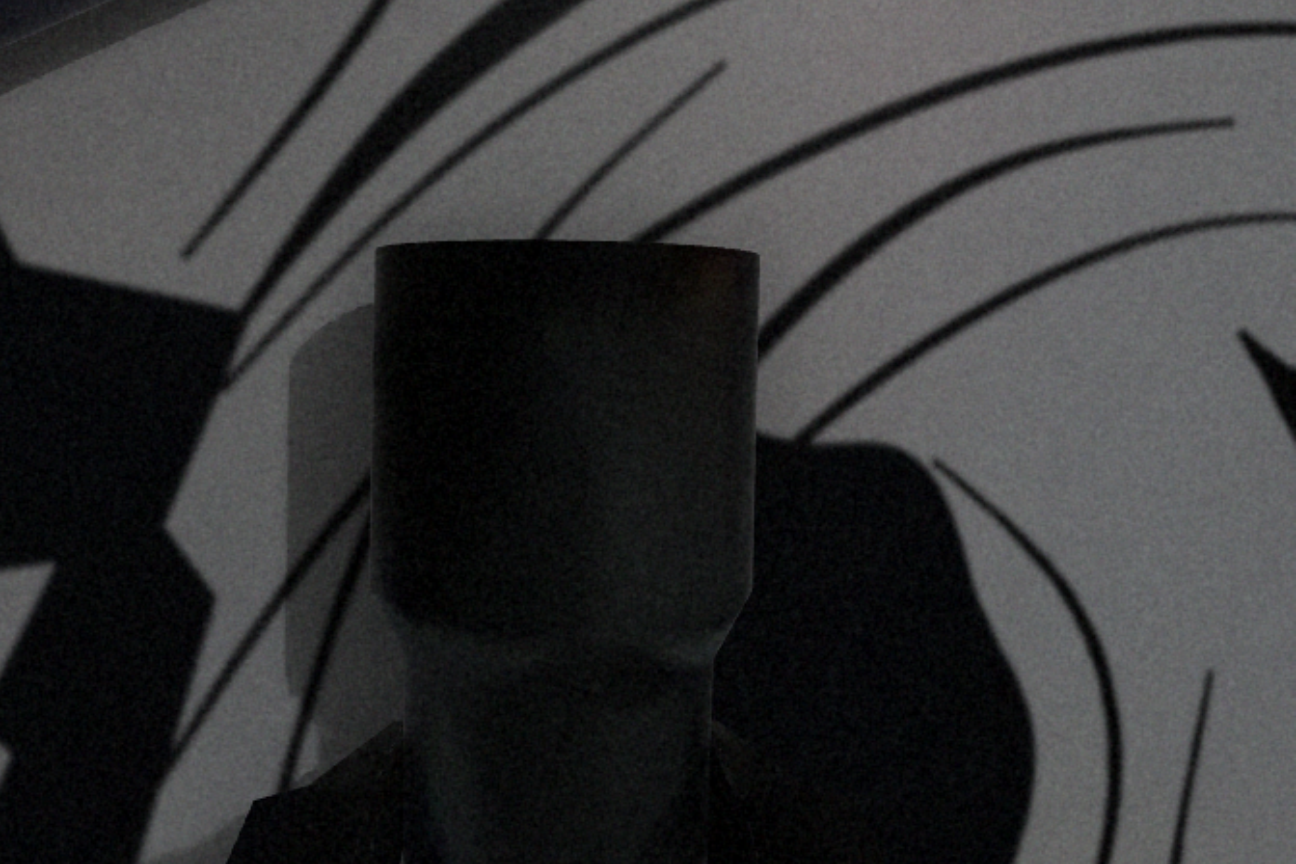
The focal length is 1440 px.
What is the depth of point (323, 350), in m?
0.183
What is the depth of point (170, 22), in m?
0.179
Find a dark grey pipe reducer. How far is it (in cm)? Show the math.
Pixel: (591, 735)
Edges: (388, 621), (730, 628)
Size in pixels = √((730 − 388)² + (628 − 621)²) = 342 px
True size ≈ 3.6 cm
Depth = focal length × true size / size in pixels = 1440 × 3.6 / 342 = 15.2 cm
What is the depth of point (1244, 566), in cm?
20.5
